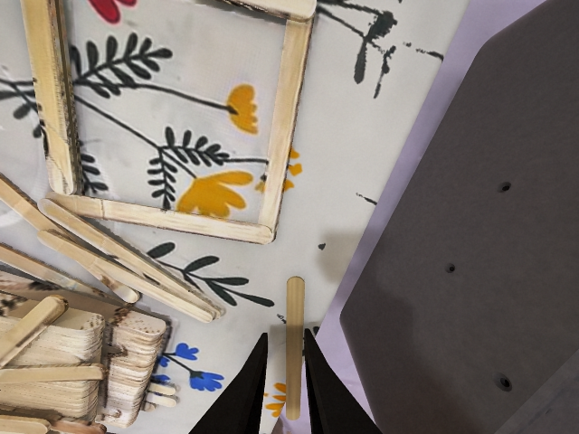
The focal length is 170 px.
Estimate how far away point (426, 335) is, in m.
0.160
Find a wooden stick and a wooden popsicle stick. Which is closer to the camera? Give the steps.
Wooden stick: at (25, 337), depth: about 8.4 cm
Wooden popsicle stick: at (295, 291), depth: about 11.2 cm
Comparison: 8.4 < 11.2
Closer: wooden stick
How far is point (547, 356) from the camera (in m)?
0.097
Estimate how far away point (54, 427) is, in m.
0.102
